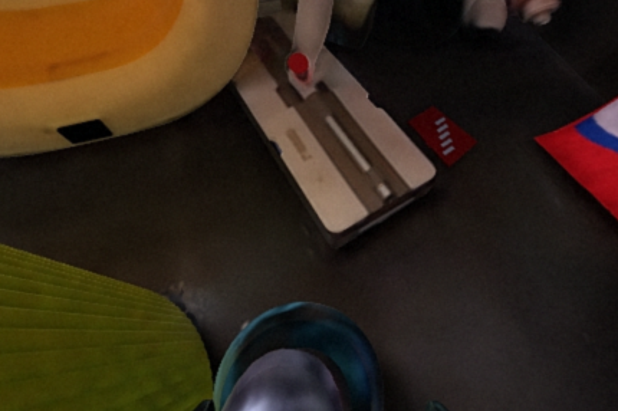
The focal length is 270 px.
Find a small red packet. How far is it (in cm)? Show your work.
Position in the image: (436, 122)
Edges: (423, 112), (462, 155)
Apparent size = sqrt((462 - 423)^2 + (155 - 112)^2) = 58 px
True size: about 8.3 cm
Distance = focal length * true size / apparent size = 270 * 8.3 / 58 = 38.6 cm
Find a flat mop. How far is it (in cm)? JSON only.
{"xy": [329, 142], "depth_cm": 31.9}
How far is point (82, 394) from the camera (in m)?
0.110
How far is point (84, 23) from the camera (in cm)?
33.4
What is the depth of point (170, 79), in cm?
31.3
